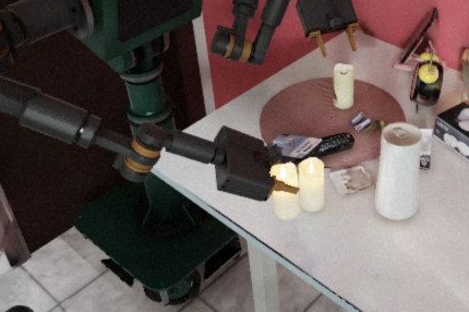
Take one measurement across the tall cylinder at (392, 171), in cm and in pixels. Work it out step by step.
Physical size ≈ 8.0 cm
Edges: (378, 170), (418, 174)
Size in pixels = √((418 − 378)² + (174 − 170)²) = 40 px
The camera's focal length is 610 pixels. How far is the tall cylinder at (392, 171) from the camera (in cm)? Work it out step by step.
Distance from the camera = focal length × physical size / size in pixels = 610 × 8.0 / 40 = 122.0 cm
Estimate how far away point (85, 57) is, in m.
2.130
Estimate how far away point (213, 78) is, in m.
2.658
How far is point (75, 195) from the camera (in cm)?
232.3
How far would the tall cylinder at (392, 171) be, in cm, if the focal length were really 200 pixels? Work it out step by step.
Distance from the camera = focal length × physical size / size in pixels = 200 × 8.0 / 40 = 40.0 cm
